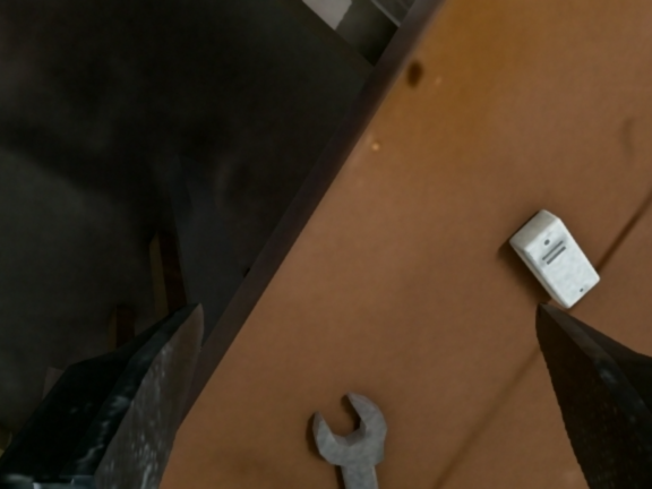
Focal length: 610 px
Check which of the point at <315, 417> and the point at <86, 378> is farther from the camera. Answer: the point at <315, 417>
How far is it from the grey spanner @ <369, 445> over to the point at <58, 429>? Report lengths in inches. Roughly is fine. Answer: 9 inches
How far off is the small rectangular box @ <557, 243> from whoever took this picture? Report lengths in inches. Roughly is fine. Answer: 10 inches
Is the grey spanner @ <369, 445> more than 16 inches from where the picture was taken? Answer: no
